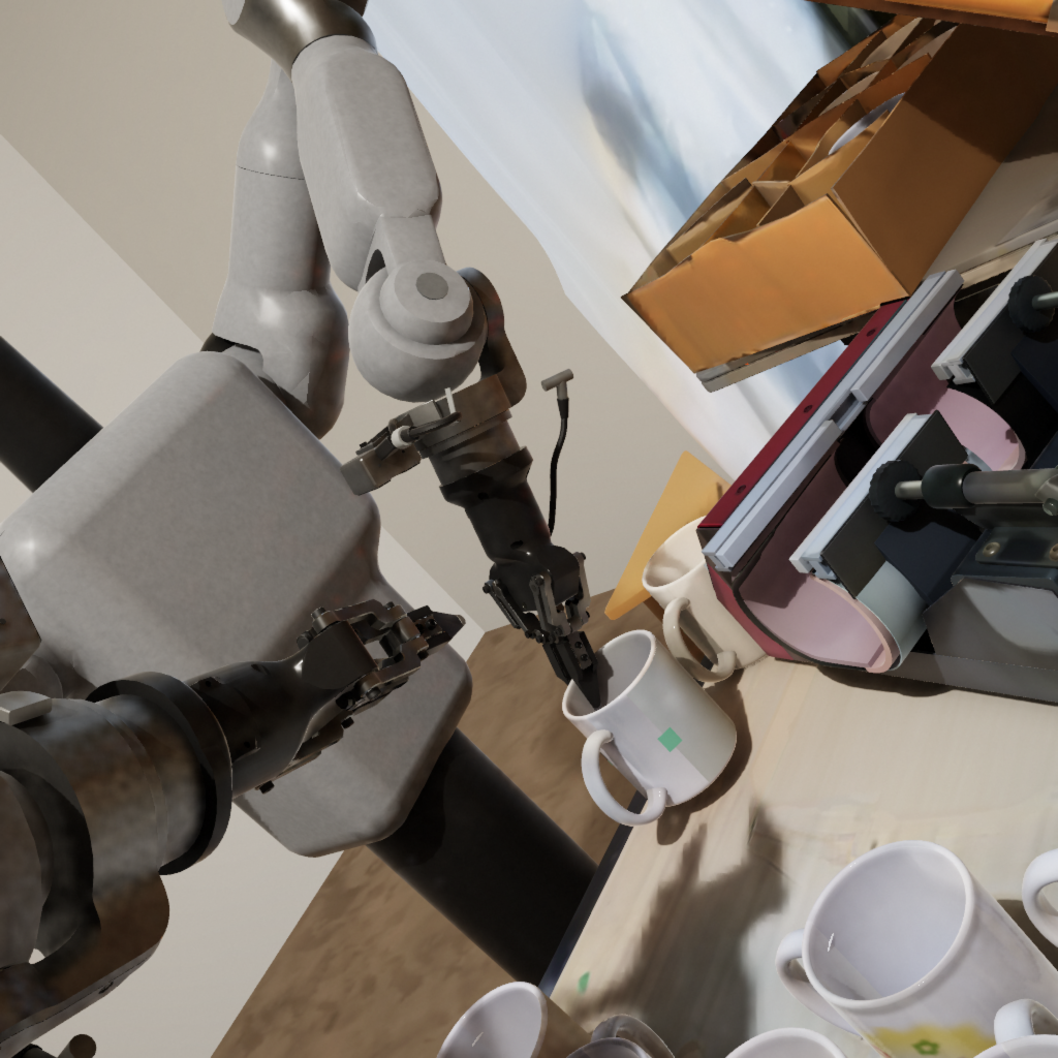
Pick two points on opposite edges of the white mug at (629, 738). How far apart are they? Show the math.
True size ≈ 10.8 cm
Edges: (584, 780), (695, 679)
Apparent size = √((695 - 584)² + (780 - 679)²) = 150 px
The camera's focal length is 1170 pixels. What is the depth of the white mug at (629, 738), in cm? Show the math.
Distance from the camera = focal length × true size / apparent size = 1170 × 10.8 / 150 = 84.2 cm
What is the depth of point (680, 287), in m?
1.069
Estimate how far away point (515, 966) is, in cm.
105.4
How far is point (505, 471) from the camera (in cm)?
80.6
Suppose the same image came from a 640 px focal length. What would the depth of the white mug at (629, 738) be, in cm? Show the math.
Distance from the camera = focal length × true size / apparent size = 640 × 10.8 / 150 = 46.1 cm
